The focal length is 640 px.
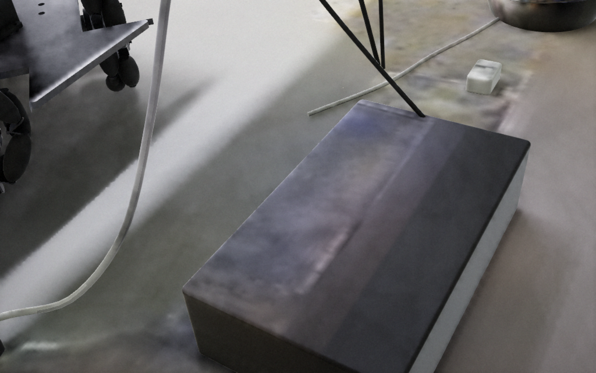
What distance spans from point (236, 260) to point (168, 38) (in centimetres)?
62.2

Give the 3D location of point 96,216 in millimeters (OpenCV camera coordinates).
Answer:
(-233, 35, 740)

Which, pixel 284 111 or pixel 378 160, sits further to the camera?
pixel 284 111

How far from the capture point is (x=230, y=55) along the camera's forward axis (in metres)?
1.007

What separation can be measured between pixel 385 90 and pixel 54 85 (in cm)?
44.7

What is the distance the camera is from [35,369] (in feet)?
1.925

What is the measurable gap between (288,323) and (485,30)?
70.0 centimetres

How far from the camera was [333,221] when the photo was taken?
57.9 cm

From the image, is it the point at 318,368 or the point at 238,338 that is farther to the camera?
the point at 238,338

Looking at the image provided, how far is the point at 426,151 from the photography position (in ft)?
2.122

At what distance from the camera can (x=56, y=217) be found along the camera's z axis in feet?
2.441

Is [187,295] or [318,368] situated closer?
[318,368]

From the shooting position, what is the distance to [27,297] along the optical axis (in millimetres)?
653

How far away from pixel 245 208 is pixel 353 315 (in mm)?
269

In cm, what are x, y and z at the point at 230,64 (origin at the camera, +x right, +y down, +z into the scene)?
(-10.4, -18.8, 98.6)

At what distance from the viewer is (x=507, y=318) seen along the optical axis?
59.5 centimetres

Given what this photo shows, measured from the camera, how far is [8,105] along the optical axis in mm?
671
